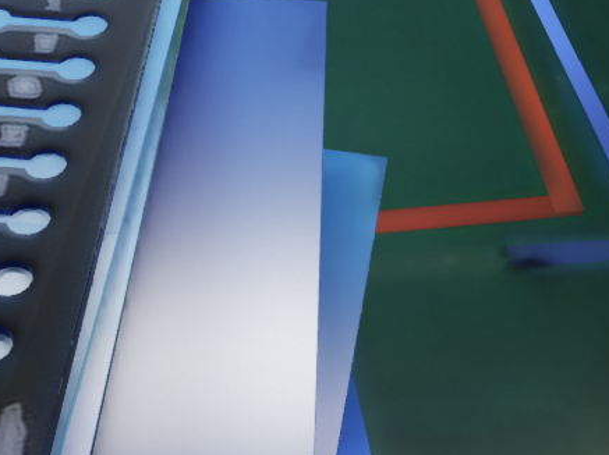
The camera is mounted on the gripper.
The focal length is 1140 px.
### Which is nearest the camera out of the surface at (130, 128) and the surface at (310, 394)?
surface at (310, 394)

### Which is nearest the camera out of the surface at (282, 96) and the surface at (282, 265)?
surface at (282, 265)

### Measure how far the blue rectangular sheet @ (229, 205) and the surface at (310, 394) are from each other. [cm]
7.2

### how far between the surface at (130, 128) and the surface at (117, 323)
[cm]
7.2

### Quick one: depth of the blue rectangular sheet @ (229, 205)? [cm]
34.3

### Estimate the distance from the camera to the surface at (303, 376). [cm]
30.1

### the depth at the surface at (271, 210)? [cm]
34.2

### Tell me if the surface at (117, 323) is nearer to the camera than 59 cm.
Yes

